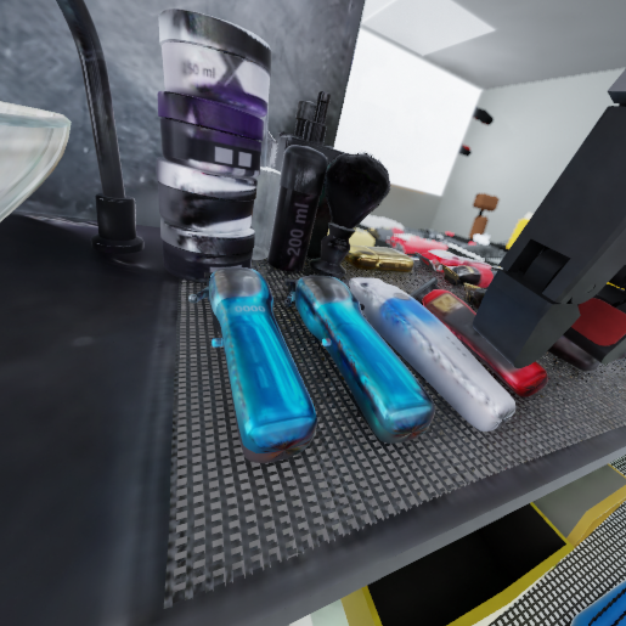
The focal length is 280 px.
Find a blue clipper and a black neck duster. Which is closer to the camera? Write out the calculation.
Blue clipper: pixel (268, 361), depth ≈ 14.5 cm
Black neck duster: pixel (347, 198), depth ≈ 31.5 cm
Compare the depths: 14.5 < 31.5
Closer: blue clipper
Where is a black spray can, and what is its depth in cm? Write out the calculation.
Location: (287, 247)
Edge pixels: (282, 269), (299, 192)
Apparent span = √((299 - 282)² + (269 - 192)²) = 79 px
Actual span ≈ 9.5 cm
Depth = focal length · actual span / apparent span = 280 · 9.5 / 79 = 33.7 cm
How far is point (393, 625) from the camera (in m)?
0.190
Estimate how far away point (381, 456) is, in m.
0.146
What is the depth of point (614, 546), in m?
0.276
